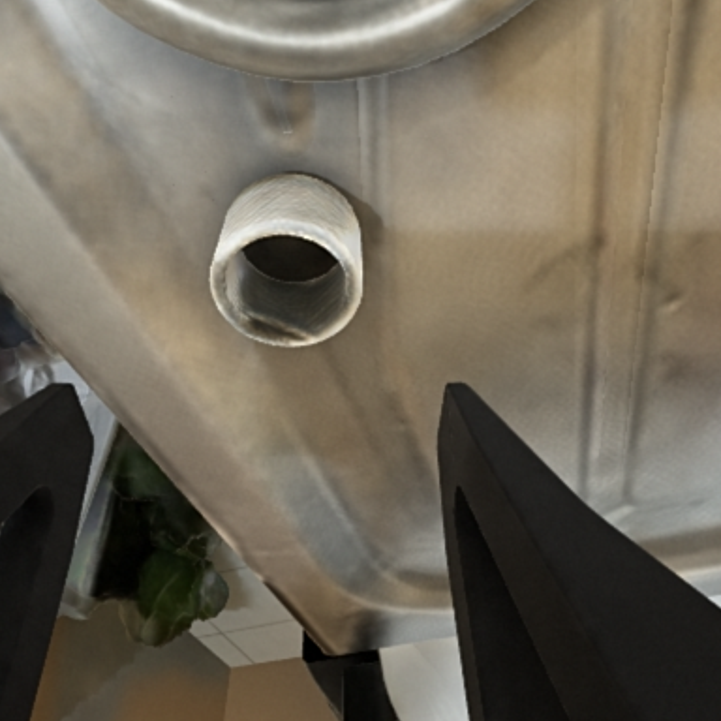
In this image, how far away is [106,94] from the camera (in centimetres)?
11.1

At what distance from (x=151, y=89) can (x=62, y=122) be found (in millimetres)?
18

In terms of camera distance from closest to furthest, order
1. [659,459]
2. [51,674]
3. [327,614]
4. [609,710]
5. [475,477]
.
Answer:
[609,710] < [475,477] < [659,459] < [327,614] < [51,674]

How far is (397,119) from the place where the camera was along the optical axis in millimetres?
115

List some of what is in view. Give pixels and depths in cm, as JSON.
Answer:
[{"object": "small white ring", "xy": [310, 318], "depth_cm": 12.6}]

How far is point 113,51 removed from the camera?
10.6 centimetres

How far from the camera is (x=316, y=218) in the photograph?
0.109 m

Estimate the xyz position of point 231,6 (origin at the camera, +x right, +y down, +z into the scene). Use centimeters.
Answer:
(-2.0, -5.4, 8.9)

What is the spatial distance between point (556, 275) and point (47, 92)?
11.1 cm

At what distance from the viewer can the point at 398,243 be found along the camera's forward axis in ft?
0.436

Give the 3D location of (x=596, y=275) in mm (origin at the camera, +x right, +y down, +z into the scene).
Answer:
(54, -20, 140)

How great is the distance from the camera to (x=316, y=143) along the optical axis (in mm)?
119

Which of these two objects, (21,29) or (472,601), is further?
(21,29)

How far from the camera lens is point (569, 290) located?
14.3 cm

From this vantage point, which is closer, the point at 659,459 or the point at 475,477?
the point at 475,477

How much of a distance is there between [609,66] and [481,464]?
0.272 feet

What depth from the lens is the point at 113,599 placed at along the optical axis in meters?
1.476
